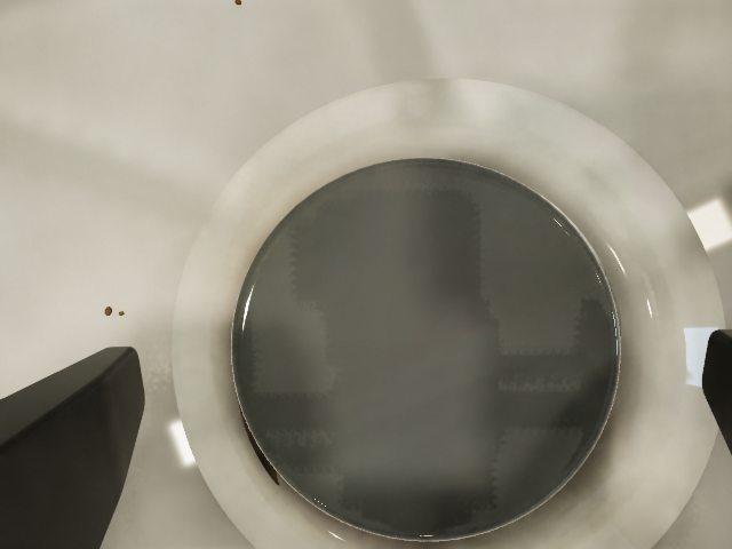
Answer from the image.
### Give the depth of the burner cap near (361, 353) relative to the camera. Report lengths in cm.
12.5

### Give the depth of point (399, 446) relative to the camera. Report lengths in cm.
12.5

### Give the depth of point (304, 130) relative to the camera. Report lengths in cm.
14.6

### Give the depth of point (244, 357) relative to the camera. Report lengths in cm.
12.6

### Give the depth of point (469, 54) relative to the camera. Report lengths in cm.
14.9

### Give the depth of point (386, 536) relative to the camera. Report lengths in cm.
13.1

